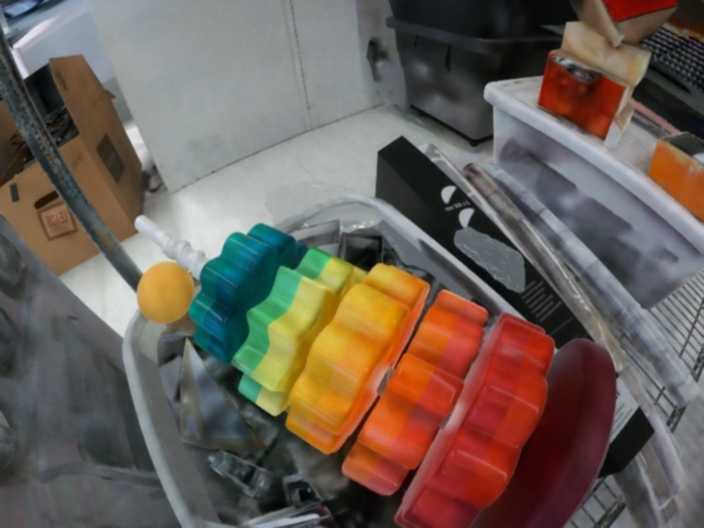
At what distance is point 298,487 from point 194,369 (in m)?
0.107

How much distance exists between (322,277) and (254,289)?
4.1cm

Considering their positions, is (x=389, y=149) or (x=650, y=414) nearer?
(x=650, y=414)

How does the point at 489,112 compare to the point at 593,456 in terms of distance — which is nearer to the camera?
the point at 593,456

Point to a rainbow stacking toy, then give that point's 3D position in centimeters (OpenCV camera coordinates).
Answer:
(407,442), at (2.3, 7.5, 12.8)

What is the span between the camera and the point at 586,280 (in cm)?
38.2

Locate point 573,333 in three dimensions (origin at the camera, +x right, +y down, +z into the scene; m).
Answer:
(0.197, 0.062, 0.251)

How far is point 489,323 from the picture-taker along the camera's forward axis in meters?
0.275

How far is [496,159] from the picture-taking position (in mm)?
534

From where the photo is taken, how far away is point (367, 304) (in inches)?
6.21

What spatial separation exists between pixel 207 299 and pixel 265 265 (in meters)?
0.041

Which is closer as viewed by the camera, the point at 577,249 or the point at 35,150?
the point at 35,150

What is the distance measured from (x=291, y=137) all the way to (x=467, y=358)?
994 mm

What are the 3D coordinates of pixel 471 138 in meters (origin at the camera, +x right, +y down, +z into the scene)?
(0.337, -0.352, 0.863)

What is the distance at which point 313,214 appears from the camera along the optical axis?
35.3 centimetres

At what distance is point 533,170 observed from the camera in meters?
0.467

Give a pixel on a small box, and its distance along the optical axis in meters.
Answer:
(577, 90), 0.357 meters

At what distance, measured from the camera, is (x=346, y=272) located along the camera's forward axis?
0.192 m

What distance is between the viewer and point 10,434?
102 mm
